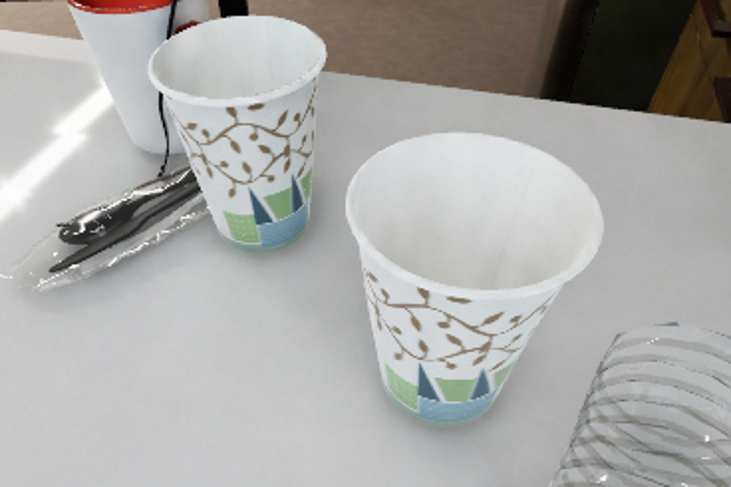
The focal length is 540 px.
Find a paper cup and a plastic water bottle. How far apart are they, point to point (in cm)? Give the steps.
Paper cup: at (213, 72), depth ≈ 31.0 cm
Plastic water bottle: at (656, 468), depth ≈ 17.8 cm
Offset in the image plane ≈ 25.5 cm
Depth offset = 31.0 - 17.8 = 13.2 cm
Distance = √(offset in the image plane² + depth offset²) = √(25.5² + 13.2²) = 28.7 cm
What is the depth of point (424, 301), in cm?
17.9
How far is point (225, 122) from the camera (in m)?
0.254
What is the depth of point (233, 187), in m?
0.291
